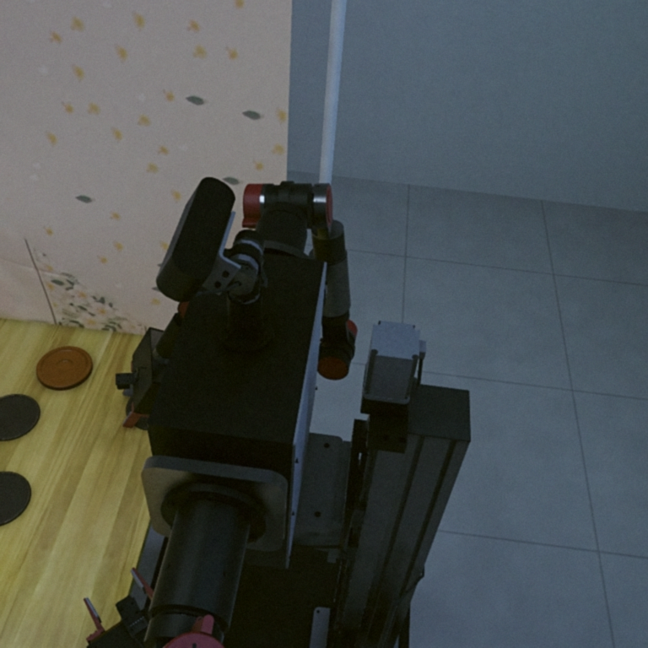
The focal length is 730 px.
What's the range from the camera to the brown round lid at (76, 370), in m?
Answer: 1.50 m or so.
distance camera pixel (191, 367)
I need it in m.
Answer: 0.82 m.
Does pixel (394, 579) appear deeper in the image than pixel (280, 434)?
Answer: yes
